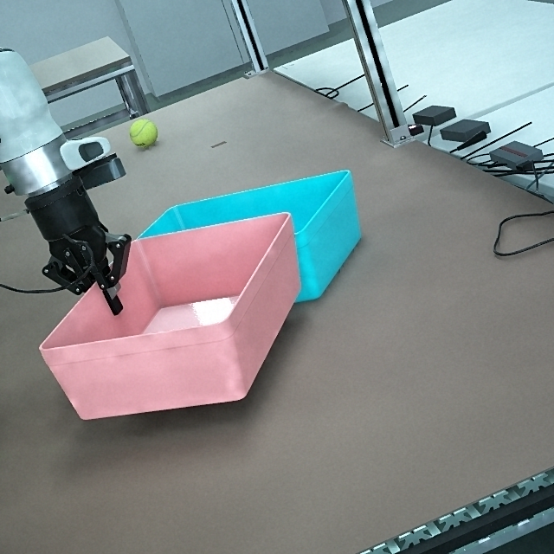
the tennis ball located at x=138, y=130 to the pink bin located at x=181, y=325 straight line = 1.37 m
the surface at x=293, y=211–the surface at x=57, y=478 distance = 0.63 m
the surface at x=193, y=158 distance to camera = 2.67 m
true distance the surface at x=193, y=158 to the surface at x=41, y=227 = 1.18 m
